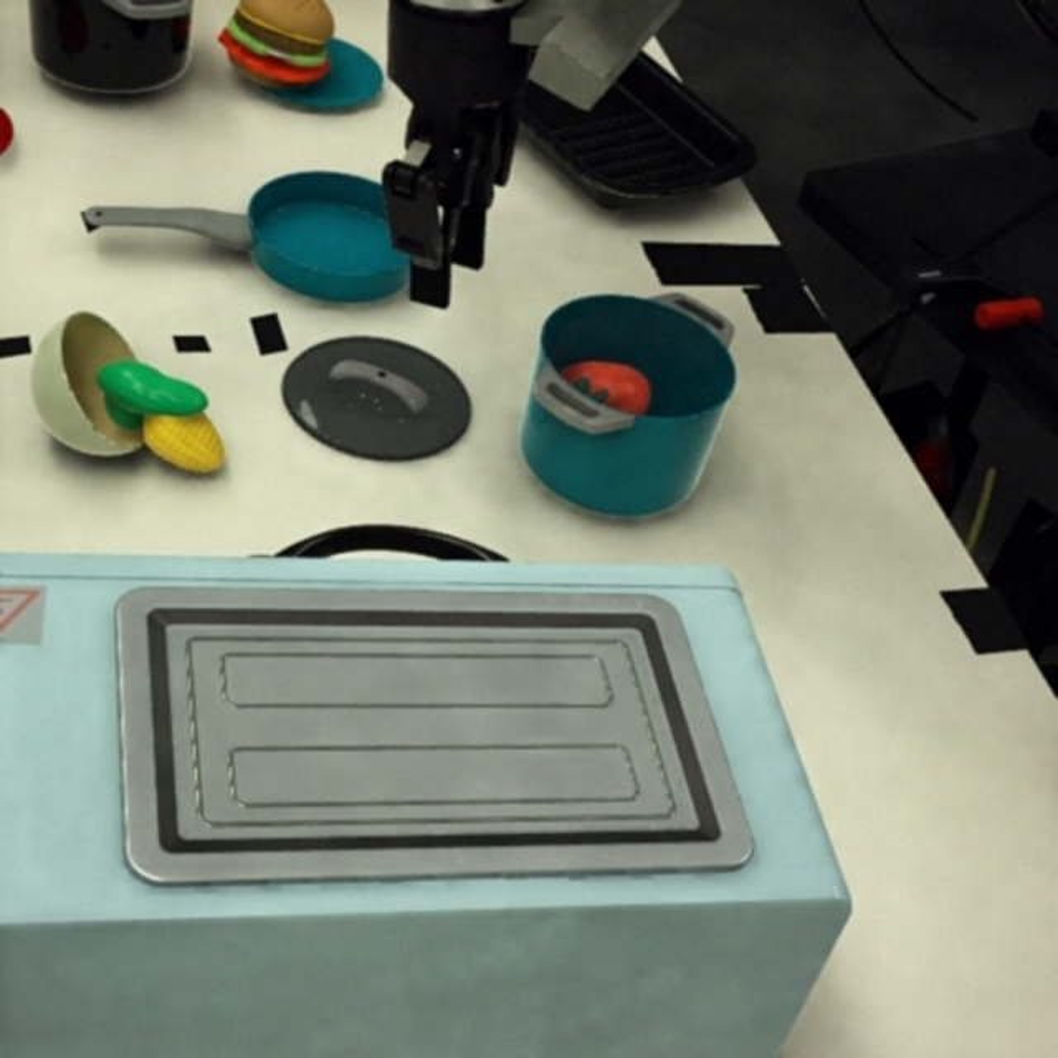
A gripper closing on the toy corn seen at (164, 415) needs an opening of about 0.04 meters.
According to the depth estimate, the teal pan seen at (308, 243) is 1.23 meters from the camera.
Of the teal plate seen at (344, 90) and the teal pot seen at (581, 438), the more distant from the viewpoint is the teal plate.
